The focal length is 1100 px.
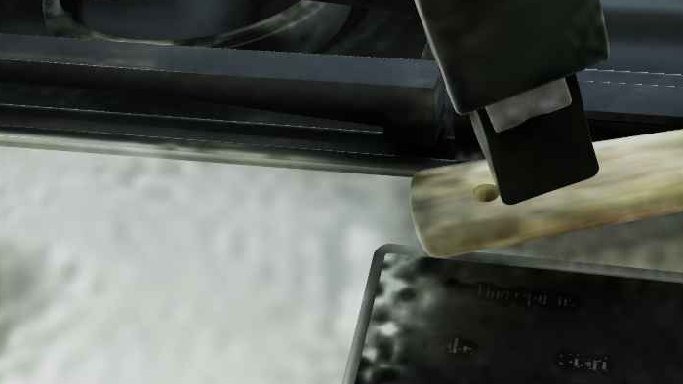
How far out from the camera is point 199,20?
1.418 ft

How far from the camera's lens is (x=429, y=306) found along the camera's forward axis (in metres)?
0.273

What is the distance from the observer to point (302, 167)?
1.003 feet

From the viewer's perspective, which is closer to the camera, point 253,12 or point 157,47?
point 157,47

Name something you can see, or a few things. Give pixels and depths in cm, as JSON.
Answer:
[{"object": "stovetop grate", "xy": [419, 100], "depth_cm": 30.1}]

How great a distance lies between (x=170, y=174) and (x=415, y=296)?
0.270 ft

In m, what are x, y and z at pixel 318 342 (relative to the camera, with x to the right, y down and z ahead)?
(-0.006, 0.037, 0.272)

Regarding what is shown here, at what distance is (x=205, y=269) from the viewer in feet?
0.953

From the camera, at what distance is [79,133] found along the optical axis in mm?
324

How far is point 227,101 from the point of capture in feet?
1.040

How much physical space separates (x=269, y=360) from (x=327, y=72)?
0.276 feet

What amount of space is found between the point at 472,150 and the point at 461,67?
0.442 feet

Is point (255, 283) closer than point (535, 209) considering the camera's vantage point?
No

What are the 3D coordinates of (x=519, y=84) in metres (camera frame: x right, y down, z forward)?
(0.029, -0.018, 0.180)

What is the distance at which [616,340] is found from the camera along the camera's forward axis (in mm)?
260

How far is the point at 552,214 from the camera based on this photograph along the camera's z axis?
0.836 feet

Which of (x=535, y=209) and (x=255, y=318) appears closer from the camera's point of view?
(x=535, y=209)

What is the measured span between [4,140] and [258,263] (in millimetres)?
93
